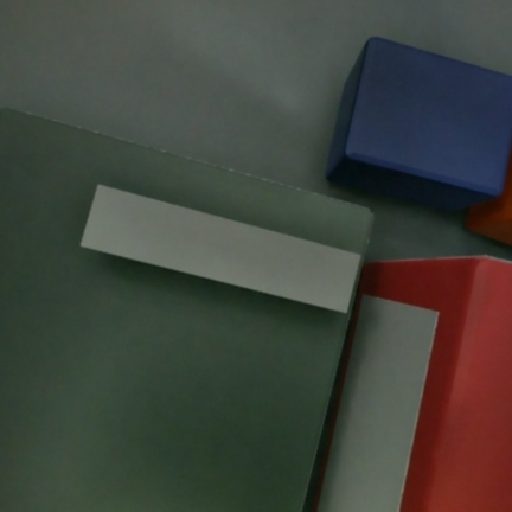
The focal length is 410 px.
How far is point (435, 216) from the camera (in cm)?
12.6
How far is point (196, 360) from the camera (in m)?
0.087
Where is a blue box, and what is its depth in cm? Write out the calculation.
Location: (404, 122)
Edges: (339, 105), (510, 148)
Apparent size = sqrt((510 - 339)^2 + (148 - 105)^2) = 176 px
Physical size ≈ 4.5 cm
Depth = focal length * physical size / apparent size = 410 * 4.5 / 176 = 10.5 cm
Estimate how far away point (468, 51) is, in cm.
12.9
